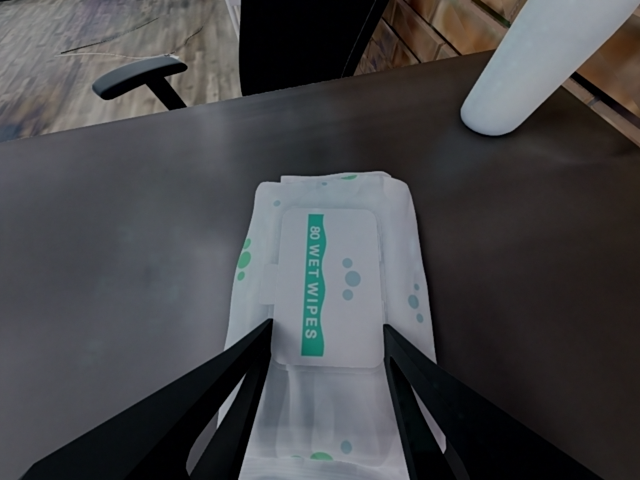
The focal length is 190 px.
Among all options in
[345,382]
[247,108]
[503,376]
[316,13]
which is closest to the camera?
[345,382]

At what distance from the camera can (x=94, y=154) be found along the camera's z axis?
8.61 inches

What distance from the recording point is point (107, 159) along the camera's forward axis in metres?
0.215

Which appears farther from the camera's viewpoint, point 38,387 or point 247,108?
point 247,108

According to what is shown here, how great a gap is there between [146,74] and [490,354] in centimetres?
87.4

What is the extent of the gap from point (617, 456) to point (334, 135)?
1.025ft

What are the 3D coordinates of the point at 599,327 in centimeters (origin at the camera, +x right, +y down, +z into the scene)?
(20.0, 6.2, 13.4)

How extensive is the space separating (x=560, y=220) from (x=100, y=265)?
1.346 ft

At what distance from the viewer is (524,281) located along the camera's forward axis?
147mm

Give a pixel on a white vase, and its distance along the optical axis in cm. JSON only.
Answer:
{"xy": [539, 58], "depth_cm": 14.6}

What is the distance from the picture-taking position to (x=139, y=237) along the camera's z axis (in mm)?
174

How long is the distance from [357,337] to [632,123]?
39.1cm

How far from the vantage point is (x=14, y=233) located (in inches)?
7.13

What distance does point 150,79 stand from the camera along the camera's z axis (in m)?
0.513

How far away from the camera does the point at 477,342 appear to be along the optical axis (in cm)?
13.3

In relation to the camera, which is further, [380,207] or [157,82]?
[157,82]

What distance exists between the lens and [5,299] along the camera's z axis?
0.157 metres

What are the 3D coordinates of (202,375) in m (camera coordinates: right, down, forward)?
(-0.035, 0.041, 0.056)
